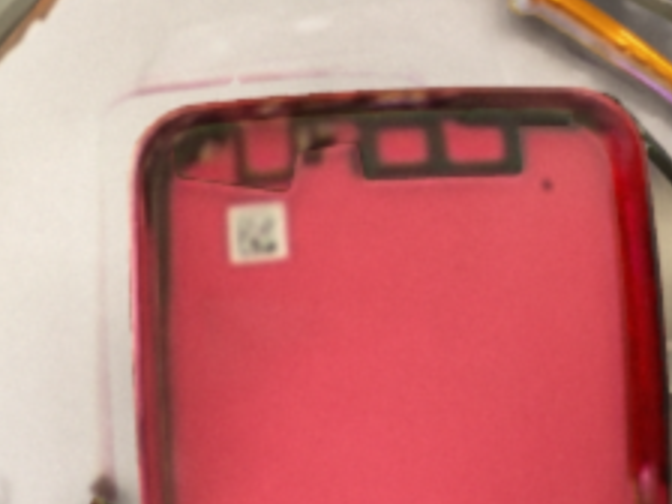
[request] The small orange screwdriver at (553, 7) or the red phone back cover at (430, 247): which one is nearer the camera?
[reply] The red phone back cover.
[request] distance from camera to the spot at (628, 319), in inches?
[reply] 4.2 inches.
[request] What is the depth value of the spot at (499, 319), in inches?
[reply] 4.2 inches.
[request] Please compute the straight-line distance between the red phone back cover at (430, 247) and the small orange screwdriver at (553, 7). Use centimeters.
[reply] 9.0 centimeters.
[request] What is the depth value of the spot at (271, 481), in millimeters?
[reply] 102 millimeters.
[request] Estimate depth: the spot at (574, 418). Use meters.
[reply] 0.105 meters.
